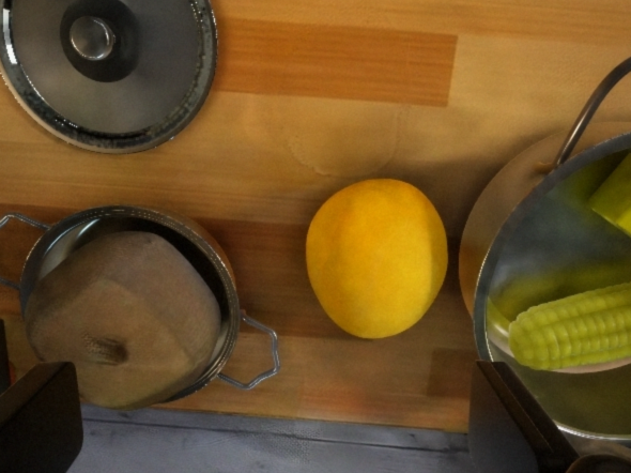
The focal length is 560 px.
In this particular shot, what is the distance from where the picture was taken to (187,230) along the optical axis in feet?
0.789

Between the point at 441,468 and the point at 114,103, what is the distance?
0.235m

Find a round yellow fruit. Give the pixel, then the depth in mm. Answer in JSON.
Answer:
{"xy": [365, 242], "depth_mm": 210}

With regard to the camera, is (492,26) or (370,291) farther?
(492,26)

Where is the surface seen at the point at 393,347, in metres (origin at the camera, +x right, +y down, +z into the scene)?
(0.040, 0.058, 0.289)

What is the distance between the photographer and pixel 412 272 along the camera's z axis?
215mm

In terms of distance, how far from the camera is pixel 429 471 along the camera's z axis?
0.275 meters

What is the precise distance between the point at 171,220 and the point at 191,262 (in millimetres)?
41

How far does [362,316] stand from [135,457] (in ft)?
0.460

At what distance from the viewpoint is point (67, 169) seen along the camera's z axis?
0.864ft

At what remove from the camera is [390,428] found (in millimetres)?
304

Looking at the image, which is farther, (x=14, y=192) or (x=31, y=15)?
(x=14, y=192)

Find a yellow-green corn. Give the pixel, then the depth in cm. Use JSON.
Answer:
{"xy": [579, 329], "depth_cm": 24.7}

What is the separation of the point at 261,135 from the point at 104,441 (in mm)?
171

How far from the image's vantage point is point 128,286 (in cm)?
21.8

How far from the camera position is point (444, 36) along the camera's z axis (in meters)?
0.241

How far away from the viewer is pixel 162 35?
24.0 cm

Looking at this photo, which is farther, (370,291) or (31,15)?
(31,15)

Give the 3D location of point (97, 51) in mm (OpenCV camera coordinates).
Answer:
(-89, -75, 228)
